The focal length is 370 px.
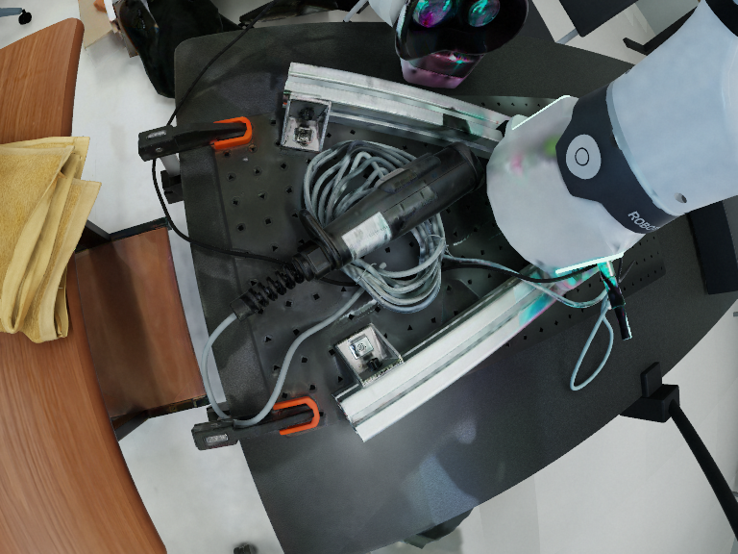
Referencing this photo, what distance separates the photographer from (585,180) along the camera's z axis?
218mm

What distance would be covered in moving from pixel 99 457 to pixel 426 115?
425 mm

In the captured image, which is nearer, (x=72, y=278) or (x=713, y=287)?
(x=72, y=278)

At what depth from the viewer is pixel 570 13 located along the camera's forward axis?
0.796 metres

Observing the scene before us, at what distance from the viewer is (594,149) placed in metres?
0.201

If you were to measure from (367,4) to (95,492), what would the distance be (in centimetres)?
166.4

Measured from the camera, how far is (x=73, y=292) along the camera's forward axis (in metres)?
0.237

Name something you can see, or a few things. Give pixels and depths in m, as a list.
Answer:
- handheld controller (378, 216): 0.289 m
- grey cable (361, 273): 0.306 m

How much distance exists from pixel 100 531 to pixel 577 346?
0.550 meters

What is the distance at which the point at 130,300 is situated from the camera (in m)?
0.842

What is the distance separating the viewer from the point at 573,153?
22.0cm

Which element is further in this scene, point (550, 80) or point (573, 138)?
point (550, 80)

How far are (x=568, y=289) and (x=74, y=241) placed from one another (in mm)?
437

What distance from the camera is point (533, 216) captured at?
278 millimetres

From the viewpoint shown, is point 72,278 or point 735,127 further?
point 72,278

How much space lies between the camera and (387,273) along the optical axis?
1.012ft

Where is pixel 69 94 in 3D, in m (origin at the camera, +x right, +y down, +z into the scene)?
(-0.305, -0.185, 0.252)

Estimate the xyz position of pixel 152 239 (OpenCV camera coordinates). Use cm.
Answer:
(-59.2, -10.4, 87.9)
